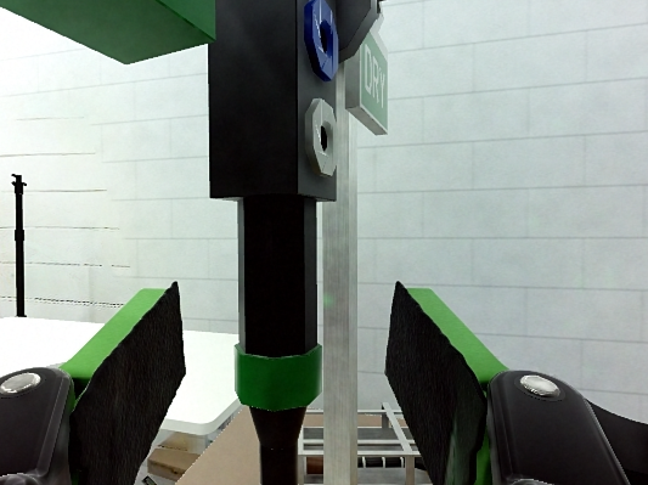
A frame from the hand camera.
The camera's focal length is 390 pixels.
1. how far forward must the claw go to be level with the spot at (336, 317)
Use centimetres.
16.5
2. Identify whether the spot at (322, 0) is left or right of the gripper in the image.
right
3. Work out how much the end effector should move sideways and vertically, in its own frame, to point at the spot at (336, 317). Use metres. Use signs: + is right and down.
[+0.032, +0.073]
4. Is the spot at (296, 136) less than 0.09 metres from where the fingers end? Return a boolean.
True
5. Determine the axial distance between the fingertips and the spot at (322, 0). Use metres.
0.035
